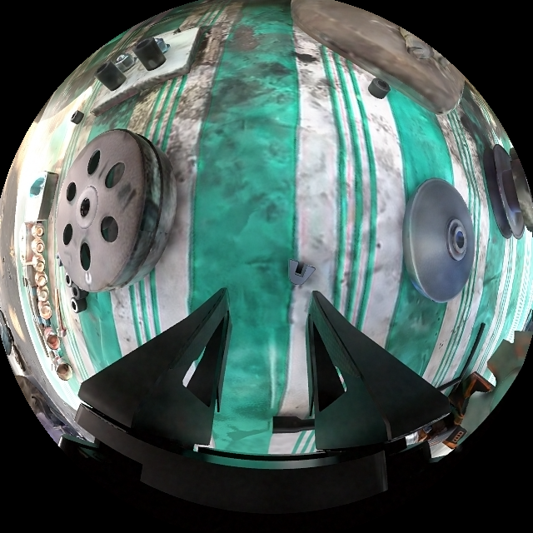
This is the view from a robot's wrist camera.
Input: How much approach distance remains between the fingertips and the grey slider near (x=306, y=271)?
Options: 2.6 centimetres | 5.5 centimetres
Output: 2.6 centimetres
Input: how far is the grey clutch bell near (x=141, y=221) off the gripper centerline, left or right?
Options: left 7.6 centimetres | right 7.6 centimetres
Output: left 7.6 centimetres
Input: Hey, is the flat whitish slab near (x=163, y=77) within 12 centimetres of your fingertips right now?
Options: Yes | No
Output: No
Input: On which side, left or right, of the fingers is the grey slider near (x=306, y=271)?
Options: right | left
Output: right
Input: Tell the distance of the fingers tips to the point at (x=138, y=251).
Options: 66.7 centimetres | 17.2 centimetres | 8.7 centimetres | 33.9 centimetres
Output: 8.7 centimetres
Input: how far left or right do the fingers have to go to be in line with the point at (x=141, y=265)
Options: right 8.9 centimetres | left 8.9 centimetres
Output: left 8.9 centimetres
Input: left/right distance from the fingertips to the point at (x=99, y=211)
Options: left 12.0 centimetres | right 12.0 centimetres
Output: left 12.0 centimetres
